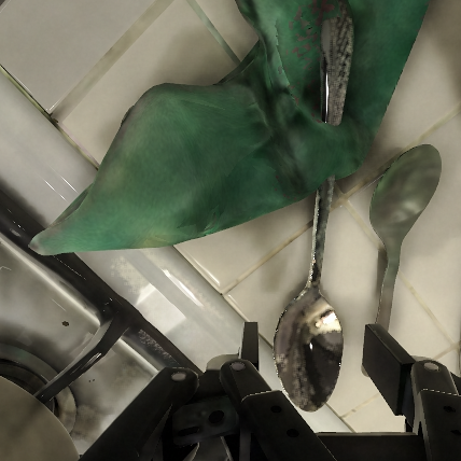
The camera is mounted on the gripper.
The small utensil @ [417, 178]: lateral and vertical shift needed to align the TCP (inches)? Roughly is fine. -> Right by 2 inches, then up by 3 inches.
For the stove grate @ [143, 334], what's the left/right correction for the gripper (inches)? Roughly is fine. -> Left by 3 inches.
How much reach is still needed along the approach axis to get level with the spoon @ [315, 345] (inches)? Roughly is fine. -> 1 inch.
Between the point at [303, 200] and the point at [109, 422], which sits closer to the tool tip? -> The point at [303, 200].
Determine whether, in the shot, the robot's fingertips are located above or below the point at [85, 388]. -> In the shot, the robot's fingertips are above the point at [85, 388].
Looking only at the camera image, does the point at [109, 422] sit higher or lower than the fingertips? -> In the camera image, the point at [109, 422] appears lower than the fingertips.
